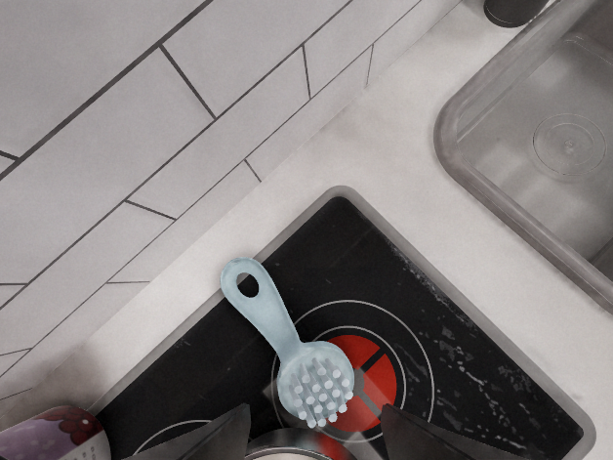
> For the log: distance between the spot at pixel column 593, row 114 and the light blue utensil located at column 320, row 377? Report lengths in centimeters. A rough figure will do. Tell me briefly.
Close to 32 centimetres.
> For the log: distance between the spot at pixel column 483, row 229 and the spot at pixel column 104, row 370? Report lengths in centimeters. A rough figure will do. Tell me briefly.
Close to 25 centimetres.
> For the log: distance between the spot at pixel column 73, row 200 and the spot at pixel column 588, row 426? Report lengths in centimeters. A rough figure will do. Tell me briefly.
Close to 26 centimetres.
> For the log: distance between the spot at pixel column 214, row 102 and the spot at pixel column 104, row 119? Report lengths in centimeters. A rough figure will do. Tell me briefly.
Close to 4 centimetres.
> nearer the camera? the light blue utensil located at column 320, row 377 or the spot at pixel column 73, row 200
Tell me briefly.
The closer one is the spot at pixel column 73, row 200.
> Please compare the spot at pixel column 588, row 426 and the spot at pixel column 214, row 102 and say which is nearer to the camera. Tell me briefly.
The spot at pixel column 214, row 102, it seems.
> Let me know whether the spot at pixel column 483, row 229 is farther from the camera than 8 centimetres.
Yes
